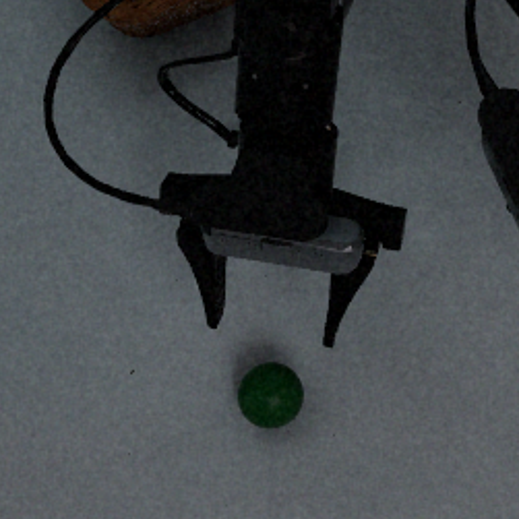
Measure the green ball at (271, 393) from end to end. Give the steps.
True span ≈ 4.2 cm
Edges: (246, 419), (293, 372)
Span in the image = sqrt((293 - 246)^2 + (419 - 372)^2) = 66 px
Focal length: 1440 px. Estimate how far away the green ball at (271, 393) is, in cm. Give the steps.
Depth = focal length * true span / span in the image = 1440 * 4.2 / 66 = 91.6 cm
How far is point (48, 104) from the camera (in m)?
0.804
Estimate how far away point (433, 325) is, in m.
0.976
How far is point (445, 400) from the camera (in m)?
0.946
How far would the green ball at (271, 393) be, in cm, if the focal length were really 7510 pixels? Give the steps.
Depth = focal length * true span / span in the image = 7510 * 4.2 / 66 = 477.9 cm
